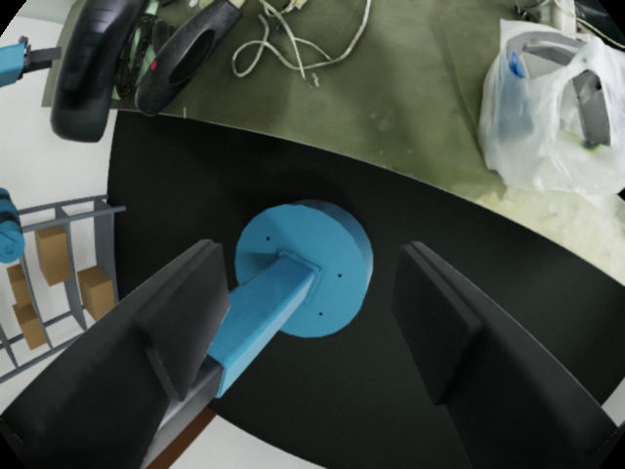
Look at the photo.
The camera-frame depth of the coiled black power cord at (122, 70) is 39 cm.
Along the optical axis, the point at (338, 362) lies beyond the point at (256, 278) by 61 cm.
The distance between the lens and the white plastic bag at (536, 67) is 13 cm.
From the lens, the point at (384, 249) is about 113 cm away.
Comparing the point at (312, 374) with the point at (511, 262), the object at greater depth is the point at (312, 374).
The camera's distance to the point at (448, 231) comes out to 102 cm.
